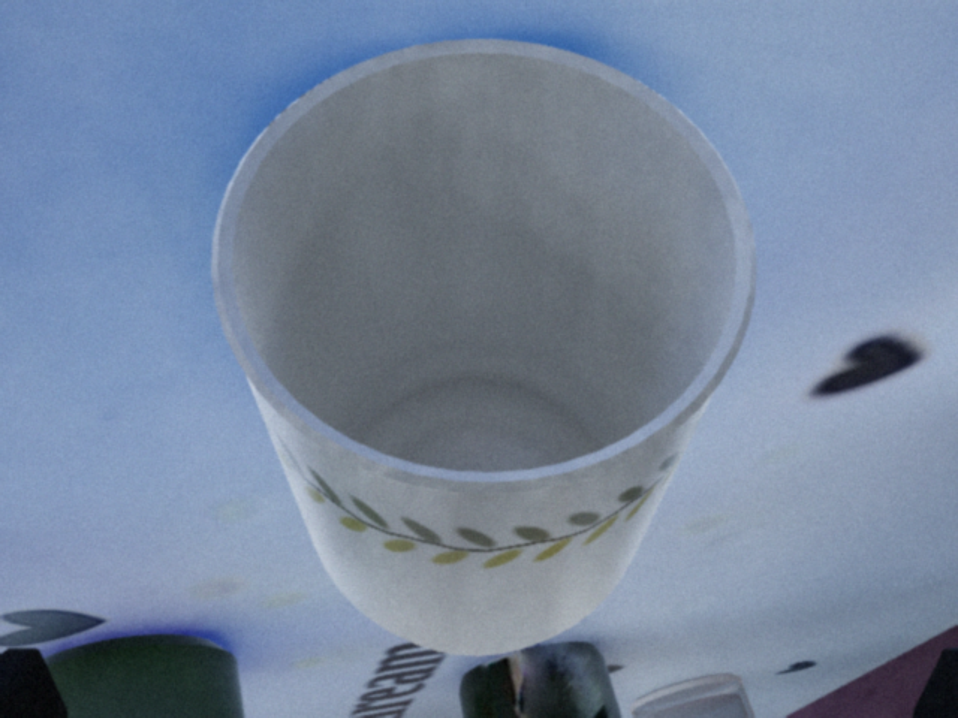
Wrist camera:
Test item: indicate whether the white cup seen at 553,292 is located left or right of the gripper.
My answer: right.

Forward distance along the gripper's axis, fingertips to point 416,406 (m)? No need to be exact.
0.09 m or so.

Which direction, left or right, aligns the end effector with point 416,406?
Left.

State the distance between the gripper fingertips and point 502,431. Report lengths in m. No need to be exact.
0.10 m from the fingertips.

